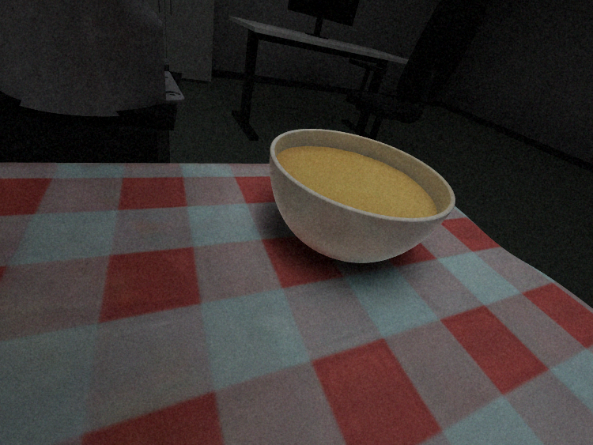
Comparing the spot at pixel (138, 24) and the white bowl at (355, 232), the smaller distance from the camera belongs to the white bowl at (355, 232).
The range from the camera to the spot at pixel (32, 16) is 21.9 centimeters.
The camera is separated from the spot at pixel (427, 215) by 16.8 centimeters.
Measured point to point, the white bowl at (355, 232) and the spot at pixel (413, 178) are 9.7 centimeters apart.
Between the spot at pixel (384, 187) and the spot at pixel (170, 88), the one closer to the camera is the spot at pixel (384, 187).
Checking the spot at pixel (413, 178) against the spot at pixel (331, 214), the farther from the camera turns out to be the spot at pixel (413, 178).
The distance from the spot at pixel (138, 24) to the spot at pixel (384, 187) is 26.9 centimeters.
